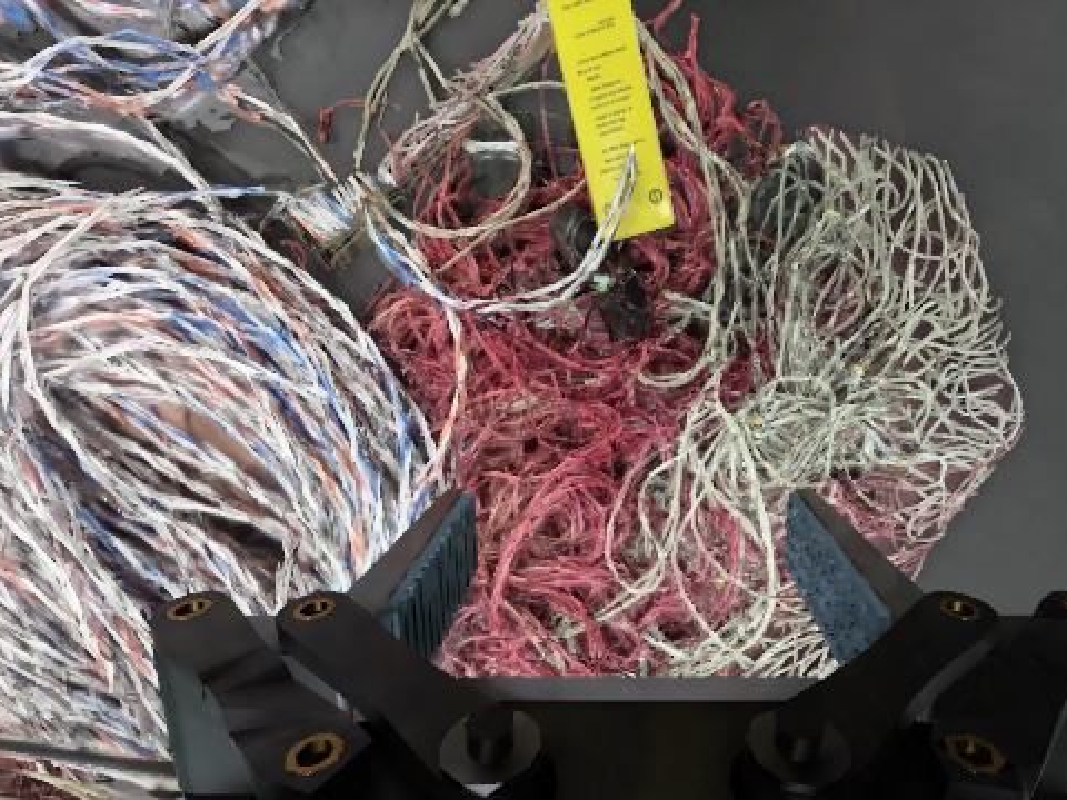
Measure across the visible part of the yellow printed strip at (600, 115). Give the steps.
Physical size ≈ 3.2 cm
Opposite edges: (573, 122), (651, 104)
Size in the image = √((651 - 573)² + (122 - 104)²) = 80 px
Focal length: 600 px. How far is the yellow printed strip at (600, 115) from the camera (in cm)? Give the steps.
Depth = focal length × physical size / size in the image = 600 × 3.2 / 80 = 24.0 cm
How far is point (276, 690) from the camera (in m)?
0.08
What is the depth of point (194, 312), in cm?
26.3
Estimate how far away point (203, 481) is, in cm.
29.3
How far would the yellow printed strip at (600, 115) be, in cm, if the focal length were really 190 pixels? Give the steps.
Depth = focal length × physical size / size in the image = 190 × 3.2 / 80 = 7.6 cm
